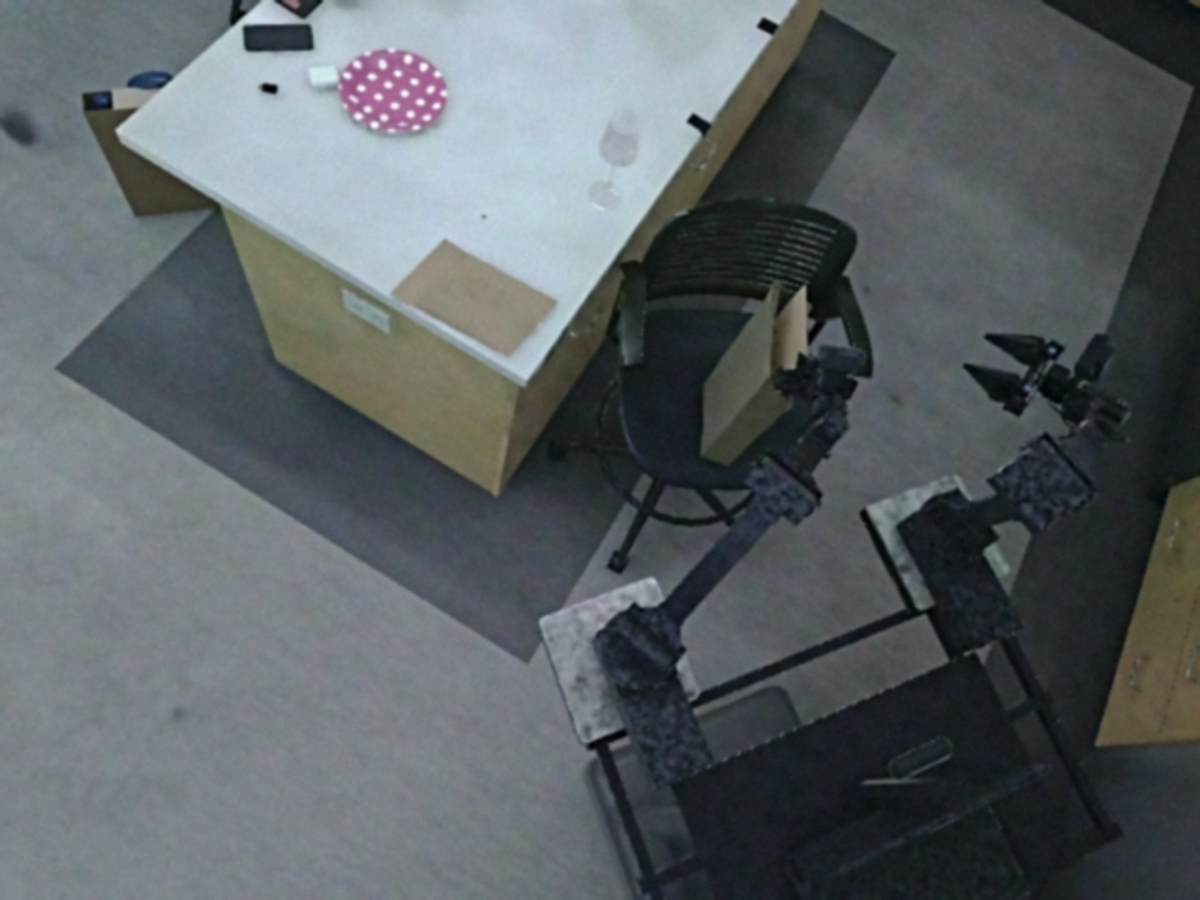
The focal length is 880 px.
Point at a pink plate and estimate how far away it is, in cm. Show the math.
Location: (396, 96)
Endpoints: (339, 90), (445, 90)
Apparent span = 445 − 339 = 106 px
True span ≈ 22.0 cm
Distance from the camera = focal length × true span ÷ apparent span = 880 × 22.0 ÷ 106 = 182.6 cm
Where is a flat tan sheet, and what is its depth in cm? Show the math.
Location: (510, 304)
Endpoints: (444, 277), (533, 329)
Apparent span = √((533 − 444)² + (329 − 277)²) = 103 px
True span ≈ 20.4 cm
Distance from the camera = focal length × true span ÷ apparent span = 880 × 20.4 ÷ 103 = 174.3 cm
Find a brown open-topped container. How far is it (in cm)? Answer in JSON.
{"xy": [734, 419], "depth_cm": 187.2}
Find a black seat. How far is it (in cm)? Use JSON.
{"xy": [677, 353], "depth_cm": 216.7}
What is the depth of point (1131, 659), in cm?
253.5
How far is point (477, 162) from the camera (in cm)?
186.2
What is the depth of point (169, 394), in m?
2.499
